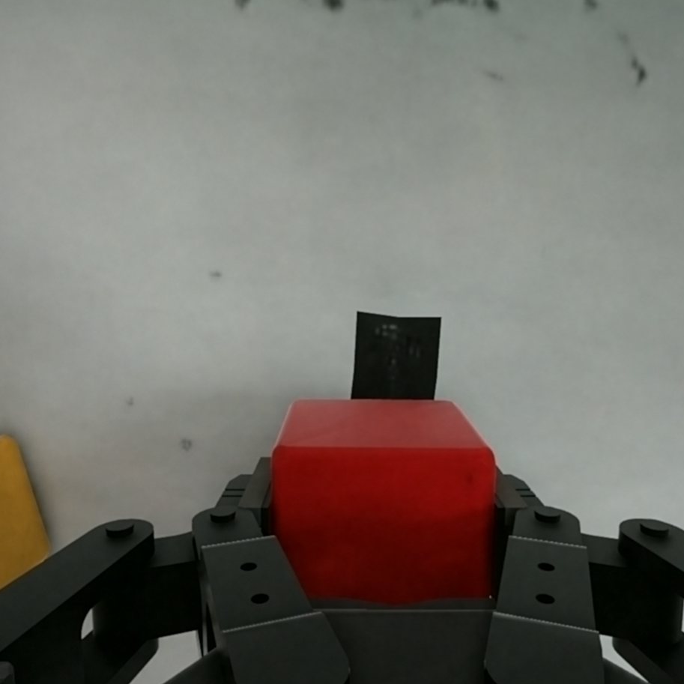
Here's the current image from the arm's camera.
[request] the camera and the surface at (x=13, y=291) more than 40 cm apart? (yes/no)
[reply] No.
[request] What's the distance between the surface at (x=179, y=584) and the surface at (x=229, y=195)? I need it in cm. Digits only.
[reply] 13.1
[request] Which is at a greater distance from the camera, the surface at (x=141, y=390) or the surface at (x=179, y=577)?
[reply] surface at (x=141, y=390)
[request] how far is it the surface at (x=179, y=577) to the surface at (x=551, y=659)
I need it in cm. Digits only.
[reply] 7.1
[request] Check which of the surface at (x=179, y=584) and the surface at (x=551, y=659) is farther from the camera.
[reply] surface at (x=179, y=584)
